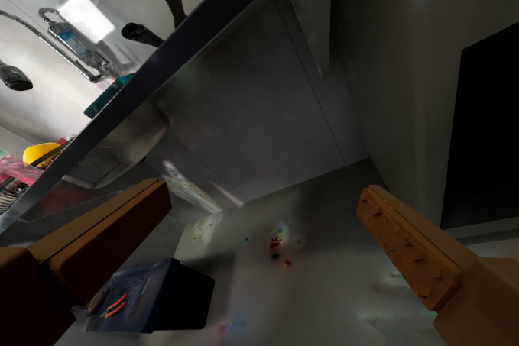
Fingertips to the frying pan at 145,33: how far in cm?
43.2 cm

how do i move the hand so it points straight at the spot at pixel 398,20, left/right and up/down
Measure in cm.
15.8 cm to the right; 12.4 cm up

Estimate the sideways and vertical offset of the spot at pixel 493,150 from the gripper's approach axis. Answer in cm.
38.5 cm to the right; 4.6 cm down

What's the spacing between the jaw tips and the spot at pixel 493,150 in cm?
44.8 cm

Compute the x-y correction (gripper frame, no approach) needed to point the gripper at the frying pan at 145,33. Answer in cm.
22.9 cm to the left; 14.7 cm up

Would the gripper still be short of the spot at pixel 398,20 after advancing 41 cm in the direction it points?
no

